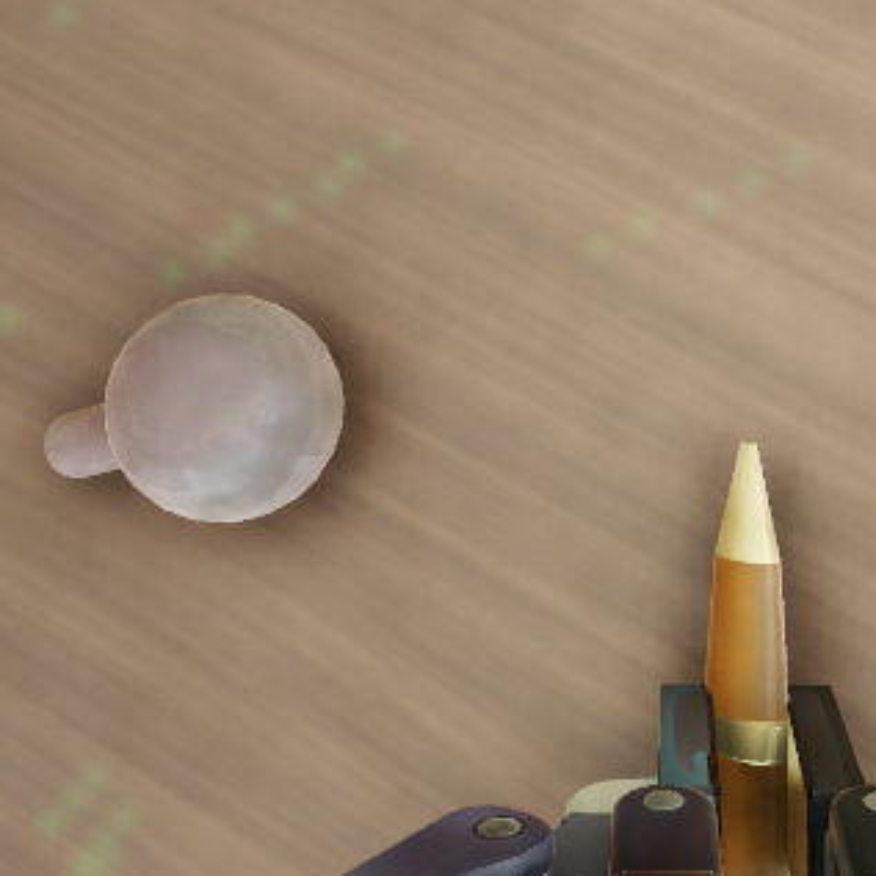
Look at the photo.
[INFO] the sphere-shaped toy near (178, 388) span across: 0.03 m
